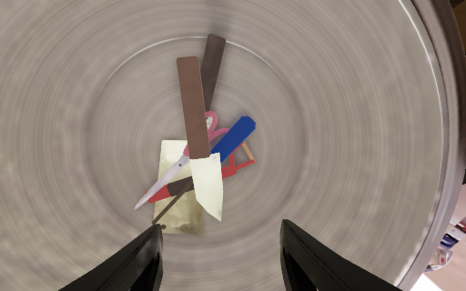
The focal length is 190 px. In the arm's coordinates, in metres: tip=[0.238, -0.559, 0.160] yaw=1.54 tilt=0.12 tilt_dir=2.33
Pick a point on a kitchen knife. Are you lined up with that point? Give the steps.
Kitchen knife: pixel (192, 86)
Where the gripper would land: (209, 146)
Offset right in the image ~ -0.018 m
Offset up in the image ~ 0.076 m
Image right, in the arm's axes = (cos(yaw), sin(yaw)) = (cos(1.54), sin(1.54)) = (0.031, 1.000)
Image up, in the arm's axes = (-sin(yaw), cos(yaw)) = (-1.000, 0.031)
Move = offset right * image right + offset up * image up = -0.018 * (0.031, 1.000) + 0.076 * (-1.000, 0.031) = (-0.077, -0.016) m
New position = tip + move = (0.238, -0.559) + (-0.077, -0.016) = (0.161, -0.575) m
Distance to move = sqrt((-0.077)**2 + (-0.016)**2) = 0.079 m
Lined up (within 0.02 m)? 0.079 >= 0.02, so no
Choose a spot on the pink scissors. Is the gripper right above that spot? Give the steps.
Pink scissors: pixel (162, 179)
Where the gripper would land: (209, 146)
Offset right in the image ~ -0.069 m
Offset up in the image ~ -0.056 m
Image right, in the arm's axes = (cos(yaw), sin(yaw)) = (cos(1.54), sin(1.54)) = (0.031, 1.000)
Image up, in the arm's axes = (-sin(yaw), cos(yaw)) = (-1.000, 0.031)
Move = offset right * image right + offset up * image up = -0.069 * (0.031, 1.000) + (-0.056) * (-1.000, 0.031) = (0.054, -0.071) m
New position = tip + move = (0.238, -0.559) + (0.054, -0.071) = (0.292, -0.630) m
Distance to move = sqrt(0.054**2 + (-0.071)**2) = 0.089 m
Lined up (within 0.02 m)? 0.089 >= 0.02, so no
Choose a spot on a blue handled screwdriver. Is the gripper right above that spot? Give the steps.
Blue handled screwdriver: pixel (228, 140)
Where the gripper would land: (209, 146)
Offset right in the image ~ 0.029 m
Offset up in the image ~ 0.004 m
Image right, in the arm's axes = (cos(yaw), sin(yaw)) = (cos(1.54), sin(1.54)) = (0.031, 1.000)
Image up, in the arm's axes = (-sin(yaw), cos(yaw)) = (-1.000, 0.031)
Move = offset right * image right + offset up * image up = 0.029 * (0.031, 1.000) + 0.004 * (-1.000, 0.031) = (-0.003, 0.029) m
New position = tip + move = (0.238, -0.559) + (-0.003, 0.029) = (0.235, -0.530) m
Distance to move = sqrt((-0.003)**2 + 0.029**2) = 0.029 m
Lined up (within 0.02 m)? 0.029 >= 0.02, so no
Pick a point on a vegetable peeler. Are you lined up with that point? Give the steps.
Vegetable peeler: pixel (162, 192)
Where the gripper would land: (209, 146)
Offset right in the image ~ -0.072 m
Offset up in the image ~ -0.078 m
Image right, in the arm's axes = (cos(yaw), sin(yaw)) = (cos(1.54), sin(1.54)) = (0.031, 1.000)
Image up, in the arm's axes = (-sin(yaw), cos(yaw)) = (-1.000, 0.031)
Move = offset right * image right + offset up * image up = -0.072 * (0.031, 1.000) + (-0.078) * (-1.000, 0.031) = (0.076, -0.074) m
New position = tip + move = (0.238, -0.559) + (0.076, -0.074) = (0.314, -0.633) m
Distance to move = sqrt(0.076**2 + (-0.074)**2) = 0.106 m
Lined up (within 0.02 m)? 0.106 >= 0.02, so no
